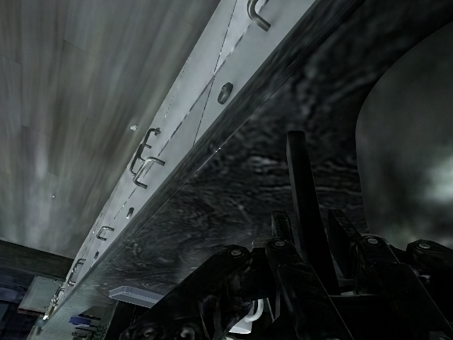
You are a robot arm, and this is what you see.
Forward distance along the gripper's axis, fingertips to the surface at [222, 106]?
=> Approx. 18.3 cm
The gripper needs to line up with the base door at [204, 74]; what side-to-side move does that take?
=> Left: 11.2 cm
How does the arm need to move the fingertips, in the gripper frame, to reach the surface at [395, 83]?
=> Right: 4.7 cm, then up: 7.7 cm, then forward: 1.5 cm
Which way is the surface at [222, 106], left or right of the gripper jaws?
=> Left
up or down, tool frame, gripper line to the base door at [204, 74], how far
=> Up: 10.3 cm
Find the distance between the base door at [204, 74] and the camera.
=> Approx. 53.2 cm
